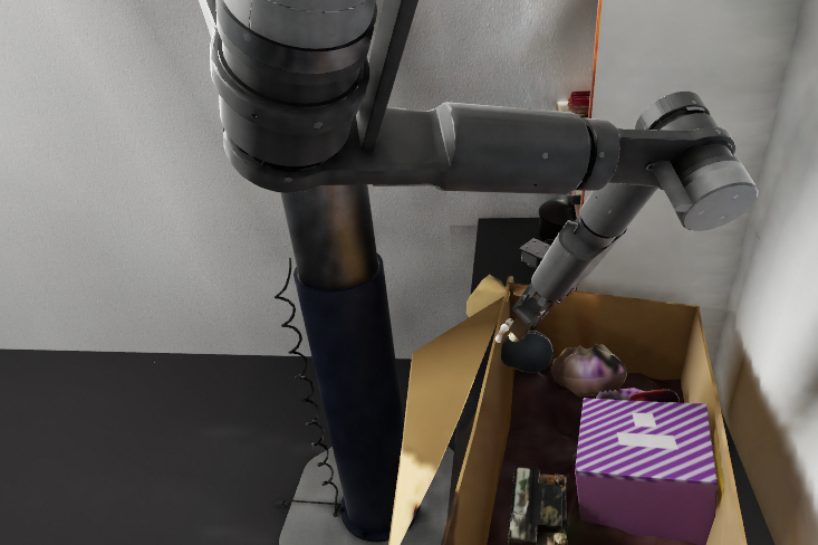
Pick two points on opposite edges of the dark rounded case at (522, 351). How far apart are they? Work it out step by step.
Actual size ≈ 8.2 cm
Edge pixels: (501, 351), (552, 351)
Size in pixels = 552 - 501 = 51 px
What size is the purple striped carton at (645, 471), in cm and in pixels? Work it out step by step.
Actual size ≈ 17.3 cm
Edge pixels: (643, 535), (649, 402)
Size in pixels = √((649 - 643)² + (535 - 402)²) = 133 px
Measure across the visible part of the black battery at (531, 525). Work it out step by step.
Actual size ≈ 7.3 cm
Edge pixels: (509, 524), (566, 529)
Size in pixels = √((566 - 509)² + (529 - 524)²) = 57 px
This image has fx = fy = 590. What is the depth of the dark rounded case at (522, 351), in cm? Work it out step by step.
Depth = focal length · actual size / size in pixels = 590 · 8.2 / 51 = 94.9 cm
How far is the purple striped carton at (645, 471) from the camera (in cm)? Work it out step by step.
Depth = focal length · actual size / size in pixels = 590 · 17.3 / 133 = 76.7 cm
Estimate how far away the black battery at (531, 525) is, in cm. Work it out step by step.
Depth = focal length · actual size / size in pixels = 590 · 7.3 / 57 = 75.6 cm
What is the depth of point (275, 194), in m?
1.848
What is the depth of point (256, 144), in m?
0.331
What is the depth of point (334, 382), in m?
1.235
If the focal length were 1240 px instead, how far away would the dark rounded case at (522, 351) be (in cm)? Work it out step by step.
Depth = focal length · actual size / size in pixels = 1240 · 8.2 / 51 = 199.4 cm
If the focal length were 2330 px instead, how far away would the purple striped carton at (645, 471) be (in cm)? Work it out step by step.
Depth = focal length · actual size / size in pixels = 2330 · 17.3 / 133 = 303.1 cm
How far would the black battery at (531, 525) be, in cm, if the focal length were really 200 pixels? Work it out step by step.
Depth = focal length · actual size / size in pixels = 200 · 7.3 / 57 = 25.6 cm
